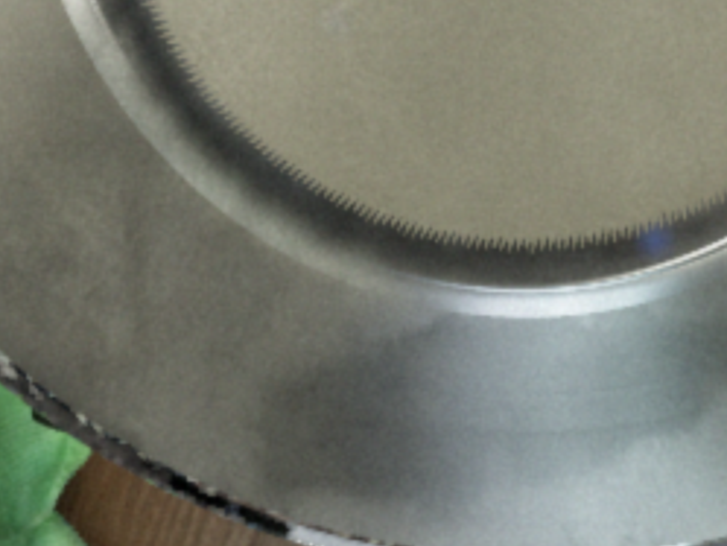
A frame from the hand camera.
Question: Camera-to-spot at pixel (576, 343) range, in cm? Leave out the unit.
Answer: 10.3

Question: Camera-to-spot at pixel (199, 360) range, in cm? Leave out the unit.
Answer: 9.6

Question: Camera-to-spot at pixel (354, 424) range, in cm? Leave out the unit.
Answer: 9.8

Question: Camera-to-spot at pixel (705, 500) range, in cm? Leave out the unit.
Answer: 9.3

